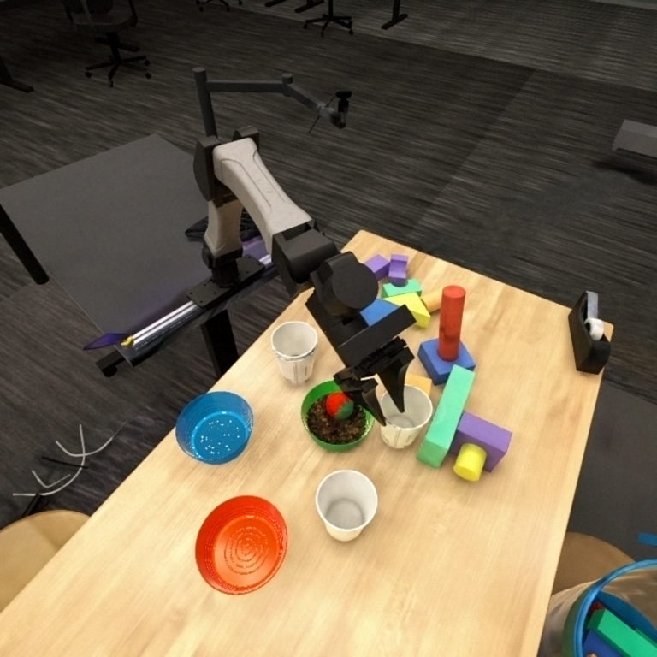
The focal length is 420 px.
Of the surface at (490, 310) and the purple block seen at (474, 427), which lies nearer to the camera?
purple block seen at (474, 427)
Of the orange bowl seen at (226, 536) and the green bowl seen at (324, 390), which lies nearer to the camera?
orange bowl
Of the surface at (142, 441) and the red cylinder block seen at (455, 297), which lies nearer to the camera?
red cylinder block seen at (455, 297)
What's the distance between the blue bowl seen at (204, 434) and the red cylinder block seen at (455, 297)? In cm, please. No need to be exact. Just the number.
47
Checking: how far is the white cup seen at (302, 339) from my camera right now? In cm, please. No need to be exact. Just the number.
76
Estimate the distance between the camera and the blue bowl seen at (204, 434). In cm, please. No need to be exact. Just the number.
70
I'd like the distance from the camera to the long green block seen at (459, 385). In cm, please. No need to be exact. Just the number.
68
